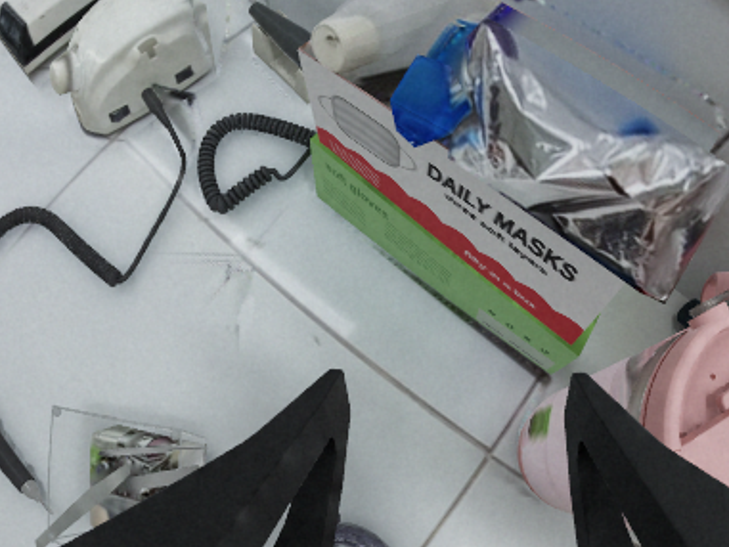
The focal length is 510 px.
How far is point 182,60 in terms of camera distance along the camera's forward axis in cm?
40.8

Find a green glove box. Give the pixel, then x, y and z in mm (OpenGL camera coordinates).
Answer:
(366,215), at (1, 40, -356)

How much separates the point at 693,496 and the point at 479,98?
0.182 meters

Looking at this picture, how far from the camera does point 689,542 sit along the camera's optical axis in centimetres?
4.4

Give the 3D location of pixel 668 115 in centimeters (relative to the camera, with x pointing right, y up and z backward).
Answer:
(15.5, 8.0, -22.2)

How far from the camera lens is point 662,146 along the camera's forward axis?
0.554 feet

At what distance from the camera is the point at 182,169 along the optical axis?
1.322ft

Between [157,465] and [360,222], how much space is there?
0.226m

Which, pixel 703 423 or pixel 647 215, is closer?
pixel 703 423

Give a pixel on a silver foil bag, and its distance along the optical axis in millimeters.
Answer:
[550, 127], 179 millimeters

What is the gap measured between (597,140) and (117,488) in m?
0.355

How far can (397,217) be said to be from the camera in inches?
12.61

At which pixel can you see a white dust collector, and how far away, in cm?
(31, 0), 41.7 cm

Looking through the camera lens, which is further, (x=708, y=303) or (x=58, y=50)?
(x=58, y=50)

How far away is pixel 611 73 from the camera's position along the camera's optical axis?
0.233m

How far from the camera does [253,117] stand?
41.9 cm

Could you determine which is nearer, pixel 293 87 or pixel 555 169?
pixel 555 169

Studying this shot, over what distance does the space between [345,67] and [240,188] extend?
0.194m

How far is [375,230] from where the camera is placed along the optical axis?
36.4 centimetres

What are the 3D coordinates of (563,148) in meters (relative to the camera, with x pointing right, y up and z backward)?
(0.074, 0.046, -0.176)
